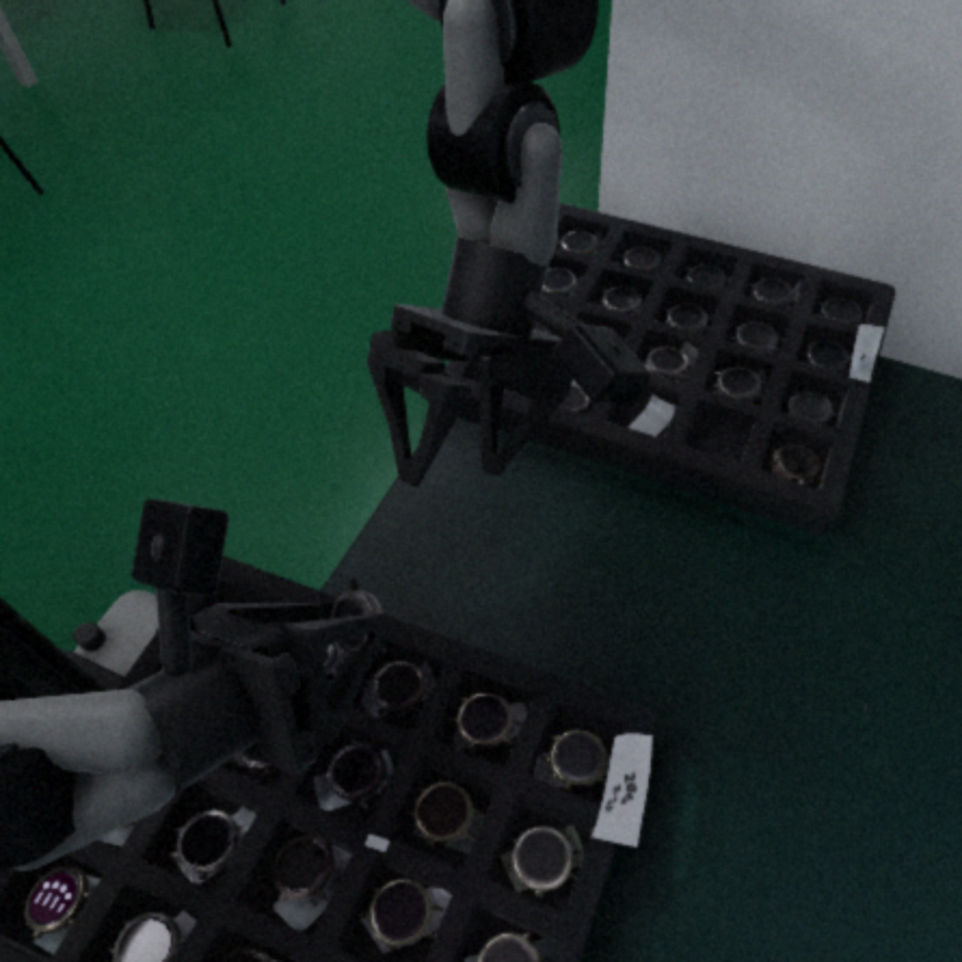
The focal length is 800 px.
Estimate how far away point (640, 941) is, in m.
0.522
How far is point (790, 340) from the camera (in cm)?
76.6
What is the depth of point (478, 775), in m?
0.547
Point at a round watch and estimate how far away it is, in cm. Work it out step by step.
Position in the image: (351, 772)
Opposite edges: (344, 799), (368, 744)
Apparent size = sqrt((368 - 344)**2 + (799 - 744)**2) = 60 px
Physical size ~ 4.0 cm
Depth = focal length * physical size / apparent size = 800 * 4.0 / 60 = 53.3 cm
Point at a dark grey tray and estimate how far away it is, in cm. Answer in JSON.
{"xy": [710, 444], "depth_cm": 73.2}
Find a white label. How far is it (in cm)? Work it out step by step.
Position in the image: (623, 800)
Opposite edges: (614, 842), (636, 733)
Apparent size = sqrt((636 - 614)**2 + (842 - 733)**2) = 111 px
Physical size ~ 7.4 cm
Depth = focal length * physical size / apparent size = 800 * 7.4 / 111 = 53.3 cm
